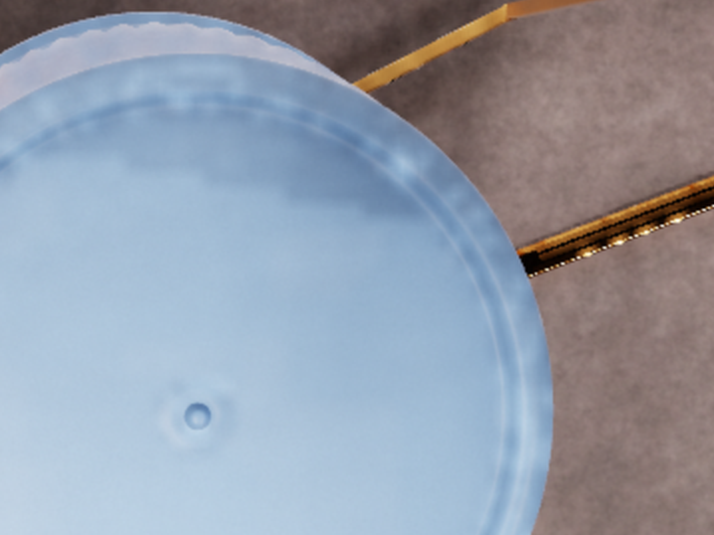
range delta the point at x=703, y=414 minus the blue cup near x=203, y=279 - 16.1 cm
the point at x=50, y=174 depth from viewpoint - 13.3 cm
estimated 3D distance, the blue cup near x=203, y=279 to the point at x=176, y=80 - 1.6 cm
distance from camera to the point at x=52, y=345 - 13.4 cm
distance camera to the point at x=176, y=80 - 13.3 cm
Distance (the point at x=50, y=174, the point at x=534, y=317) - 4.1 cm
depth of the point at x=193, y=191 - 13.5 cm
